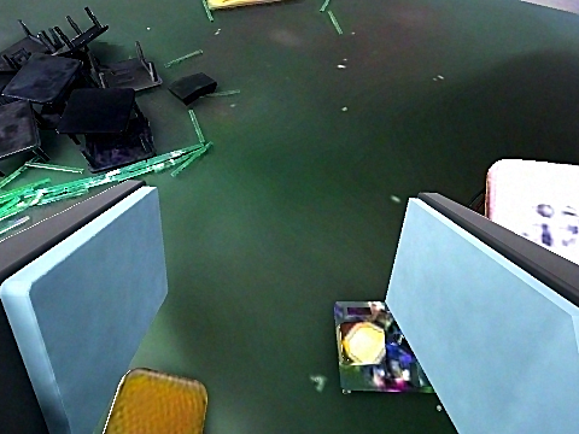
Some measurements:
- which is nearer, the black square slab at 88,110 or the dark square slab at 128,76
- The black square slab
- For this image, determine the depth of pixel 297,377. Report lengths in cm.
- 14.2 centimetres
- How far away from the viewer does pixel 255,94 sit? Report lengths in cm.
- 23.1 centimetres
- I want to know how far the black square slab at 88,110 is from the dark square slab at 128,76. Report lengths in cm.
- 5.4 centimetres
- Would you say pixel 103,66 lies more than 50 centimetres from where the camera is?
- No
